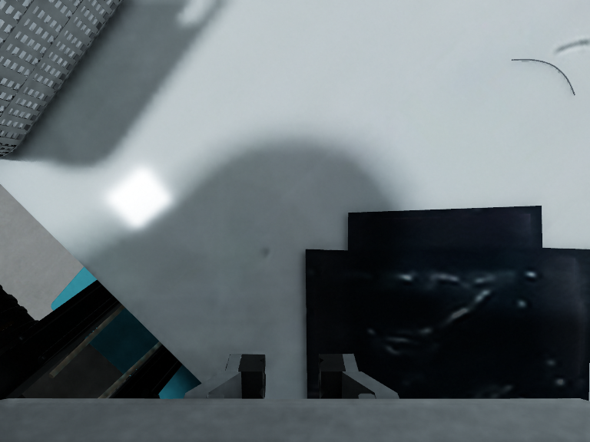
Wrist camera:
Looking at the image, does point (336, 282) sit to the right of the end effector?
yes
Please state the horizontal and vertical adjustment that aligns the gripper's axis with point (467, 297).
right: 92 millimeters, then up: 13 millimeters
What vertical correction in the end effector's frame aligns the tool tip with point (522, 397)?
down: 41 millimeters
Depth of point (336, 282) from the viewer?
238 millimeters
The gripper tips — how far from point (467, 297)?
105 millimeters
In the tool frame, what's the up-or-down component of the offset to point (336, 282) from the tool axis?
up: 21 millimeters
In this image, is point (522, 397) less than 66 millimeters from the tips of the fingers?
no
